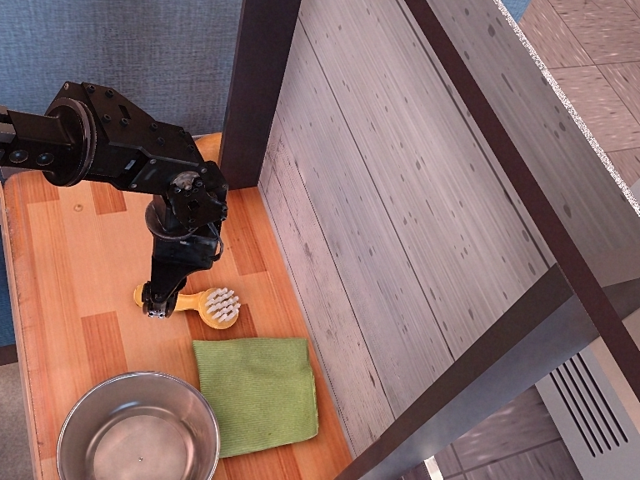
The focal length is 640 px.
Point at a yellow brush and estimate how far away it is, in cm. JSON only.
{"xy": [220, 312], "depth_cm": 57.1}
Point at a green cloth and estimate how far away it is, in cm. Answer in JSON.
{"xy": [272, 389], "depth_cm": 56.6}
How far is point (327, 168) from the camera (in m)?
0.50
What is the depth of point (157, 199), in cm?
44.1
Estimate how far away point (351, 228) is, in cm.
47.5
